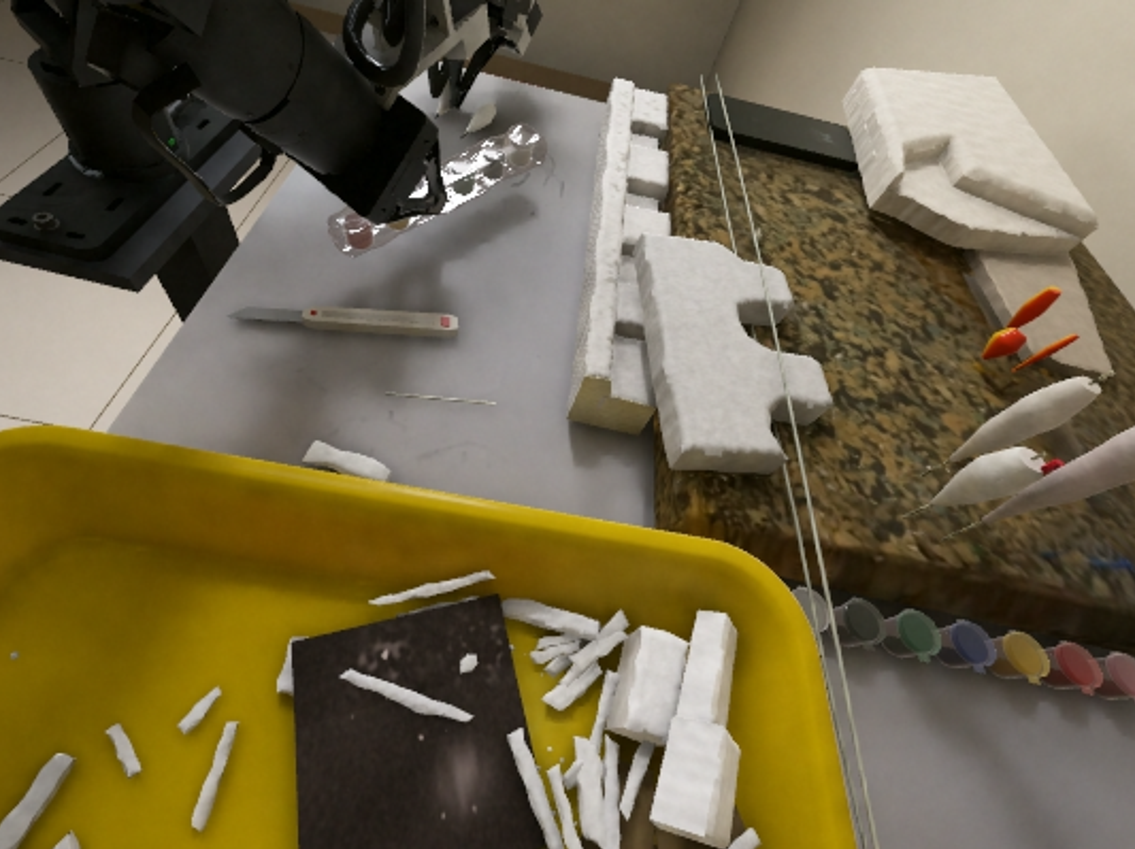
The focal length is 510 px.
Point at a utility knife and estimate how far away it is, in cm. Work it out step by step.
Pixel: (322, 322)
Endpoints: (236, 312), (457, 326)
Apparent span = √((457 − 236)² + (326 − 312)²) = 221 px
True span ≈ 14.3 cm
Distance = focal length × true span ÷ apparent span = 510 × 14.3 ÷ 221 = 33.0 cm
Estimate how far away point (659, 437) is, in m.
0.322
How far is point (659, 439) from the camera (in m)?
0.322
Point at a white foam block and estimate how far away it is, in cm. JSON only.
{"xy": [910, 126], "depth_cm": 45.3}
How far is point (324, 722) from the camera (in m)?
0.212
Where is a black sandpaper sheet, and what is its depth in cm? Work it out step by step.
Pixel: (446, 786)
Endpoints: (294, 731), (525, 721)
Apparent span = √((525 − 294)² + (731 − 721)²) = 231 px
True span ≈ 9.8 cm
Distance = focal length × true span ÷ apparent span = 510 × 9.8 ÷ 231 = 21.6 cm
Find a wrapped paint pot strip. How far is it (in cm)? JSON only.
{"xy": [352, 237], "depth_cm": 33.2}
